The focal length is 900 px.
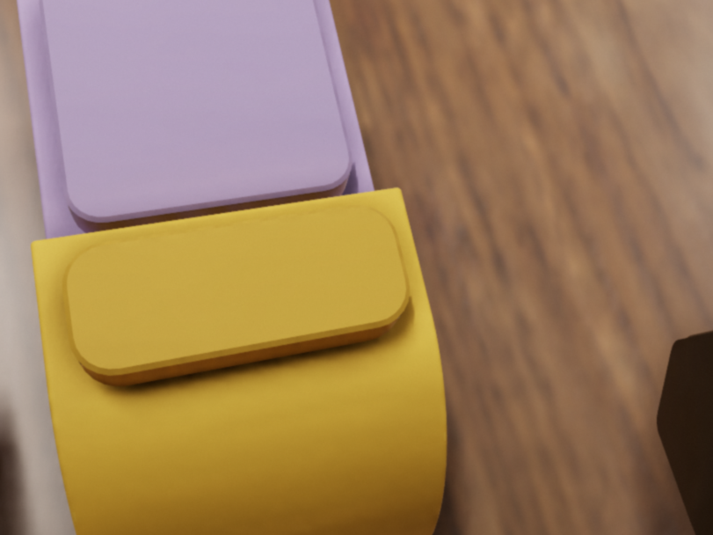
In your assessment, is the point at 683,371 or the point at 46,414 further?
the point at 46,414

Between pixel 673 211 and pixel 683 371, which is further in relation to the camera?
pixel 673 211

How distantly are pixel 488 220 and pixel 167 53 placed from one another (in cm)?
5.4

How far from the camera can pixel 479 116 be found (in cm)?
12.9

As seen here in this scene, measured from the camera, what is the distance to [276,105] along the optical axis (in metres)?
0.087

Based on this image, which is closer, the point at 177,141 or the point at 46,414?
the point at 177,141

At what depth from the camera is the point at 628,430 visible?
0.118m

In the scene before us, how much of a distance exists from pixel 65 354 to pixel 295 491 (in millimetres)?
22

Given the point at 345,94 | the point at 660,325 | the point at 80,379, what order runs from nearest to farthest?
the point at 80,379 → the point at 345,94 → the point at 660,325

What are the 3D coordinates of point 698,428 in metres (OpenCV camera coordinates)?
(0.032, 0.015, 0.083)

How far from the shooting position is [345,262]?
0.073m

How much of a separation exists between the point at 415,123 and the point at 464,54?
0.046ft

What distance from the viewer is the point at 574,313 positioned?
12.2 centimetres

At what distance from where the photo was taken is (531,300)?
12.1 centimetres

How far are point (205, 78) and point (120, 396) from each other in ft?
0.105

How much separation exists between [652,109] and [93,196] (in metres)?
0.087

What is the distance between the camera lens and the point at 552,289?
12.2cm

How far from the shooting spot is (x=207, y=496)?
0.075m

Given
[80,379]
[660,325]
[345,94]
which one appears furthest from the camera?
[660,325]

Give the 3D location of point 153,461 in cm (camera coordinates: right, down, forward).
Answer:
(-1.6, 1.5, 7.3)

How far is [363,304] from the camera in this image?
7.2cm

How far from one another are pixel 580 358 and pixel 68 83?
0.073m

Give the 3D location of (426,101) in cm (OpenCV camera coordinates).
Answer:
(1.0, -2.4, 12.9)
